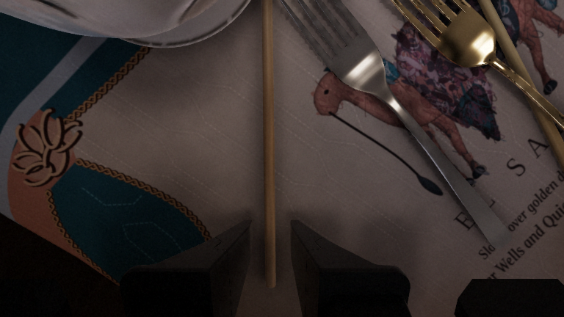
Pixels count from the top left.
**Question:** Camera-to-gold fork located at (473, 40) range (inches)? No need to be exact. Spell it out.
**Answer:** Seven inches

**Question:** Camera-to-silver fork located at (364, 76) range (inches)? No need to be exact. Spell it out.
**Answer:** Eight inches

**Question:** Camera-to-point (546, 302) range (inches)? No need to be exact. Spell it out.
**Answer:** Four inches

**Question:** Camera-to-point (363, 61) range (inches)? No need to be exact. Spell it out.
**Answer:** Eight inches

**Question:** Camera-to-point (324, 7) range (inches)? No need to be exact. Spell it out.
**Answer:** Seven inches

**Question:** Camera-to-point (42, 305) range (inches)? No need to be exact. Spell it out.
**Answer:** Four inches

